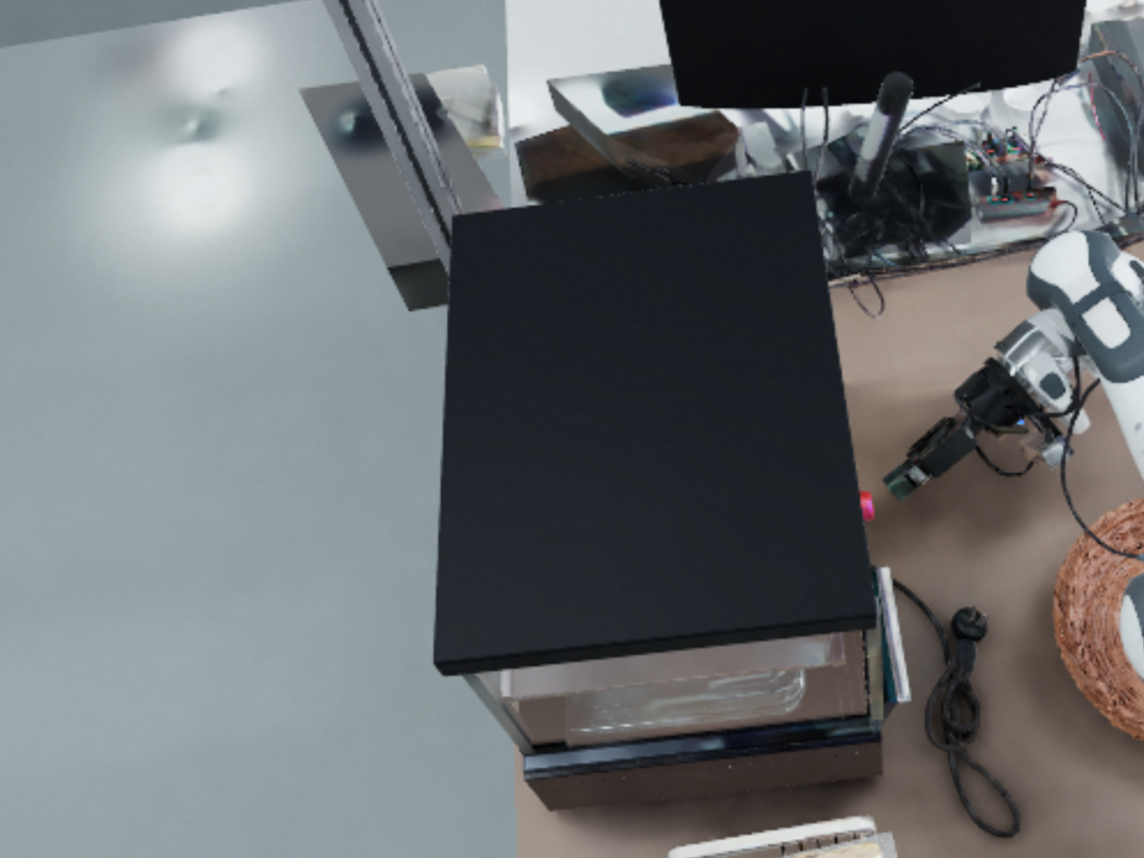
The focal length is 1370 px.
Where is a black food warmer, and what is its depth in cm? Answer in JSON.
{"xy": [762, 656], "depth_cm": 118.5}
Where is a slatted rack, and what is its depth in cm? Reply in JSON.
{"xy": [771, 838], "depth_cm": 122.8}
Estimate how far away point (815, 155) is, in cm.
183.2
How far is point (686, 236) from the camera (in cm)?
130.0
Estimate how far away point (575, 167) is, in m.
1.89
